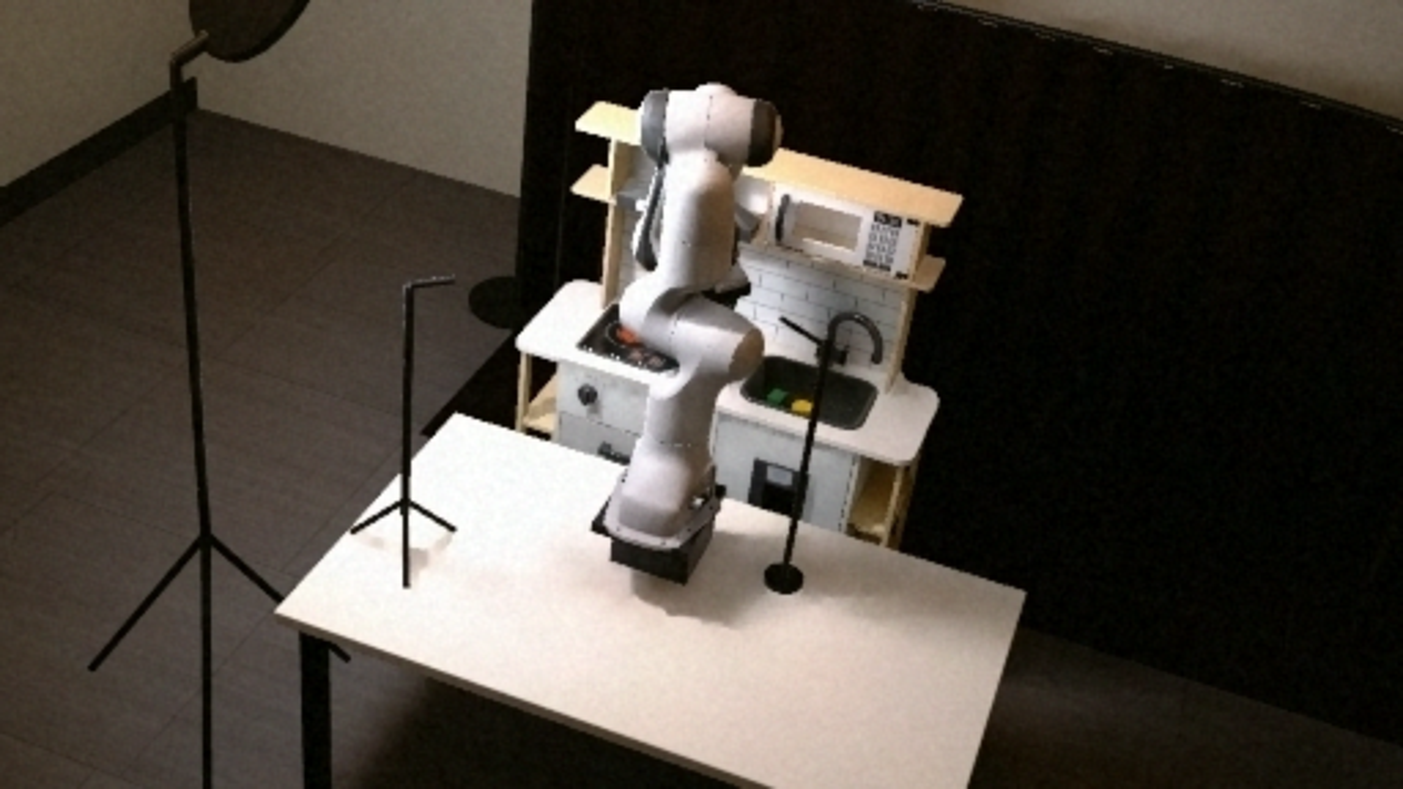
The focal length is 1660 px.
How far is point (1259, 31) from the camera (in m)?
3.906
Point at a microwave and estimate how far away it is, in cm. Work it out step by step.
Position in the image: (891, 231)
Edges: (770, 211), (912, 249)
Size in pixels = √((912 − 770)² + (249 − 211)²) = 147 px
Real size ≈ 26.9 cm
Depth = focal length × real size ÷ size in pixels = 1660 × 26.9 ÷ 147 = 303.8 cm
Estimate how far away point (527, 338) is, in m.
3.200
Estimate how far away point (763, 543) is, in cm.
294.7
